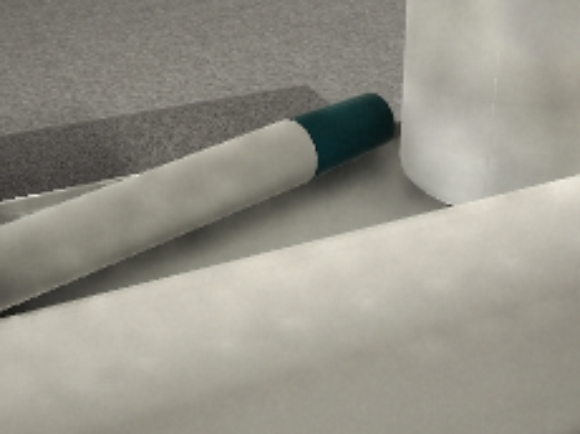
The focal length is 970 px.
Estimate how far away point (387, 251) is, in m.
0.167
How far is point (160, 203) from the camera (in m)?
0.206
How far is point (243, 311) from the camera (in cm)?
15.4
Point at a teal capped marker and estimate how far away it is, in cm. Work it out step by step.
Pixel: (175, 198)
Opposite edges: (80, 196), (105, 264)
Size in the image = √((105 - 80)² + (264 - 196)²) = 72 px
Physical size ≈ 1.5 cm
Distance = focal length · physical size / size in the image = 970 · 1.5 / 72 = 20.2 cm
